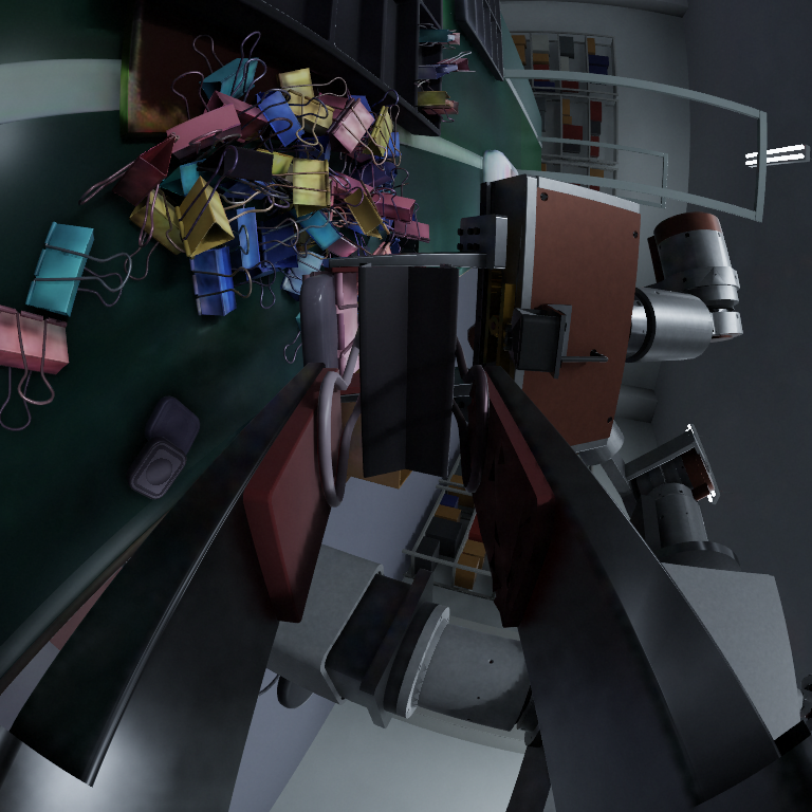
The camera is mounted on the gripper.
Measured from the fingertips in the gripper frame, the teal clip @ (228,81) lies 13.6 cm left, 18.0 cm up and 21.3 cm forward.
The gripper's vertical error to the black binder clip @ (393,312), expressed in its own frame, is 1.9 cm up.
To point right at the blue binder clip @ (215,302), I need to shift 15.0 cm left and 0.0 cm up.
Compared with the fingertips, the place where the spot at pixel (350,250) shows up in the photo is higher.
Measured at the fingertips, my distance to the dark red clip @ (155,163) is 25.3 cm.
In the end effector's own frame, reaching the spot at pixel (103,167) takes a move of 20.0 cm left, 11.1 cm up and 14.6 cm forward.
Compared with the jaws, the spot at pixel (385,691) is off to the left.
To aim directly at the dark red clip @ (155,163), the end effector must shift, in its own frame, up.
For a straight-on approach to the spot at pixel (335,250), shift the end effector 8.6 cm left and 3.4 cm up.
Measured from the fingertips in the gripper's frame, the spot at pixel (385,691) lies 2.0 cm left, 33.5 cm down and 10.7 cm forward.
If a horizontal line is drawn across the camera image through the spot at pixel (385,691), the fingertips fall above it.
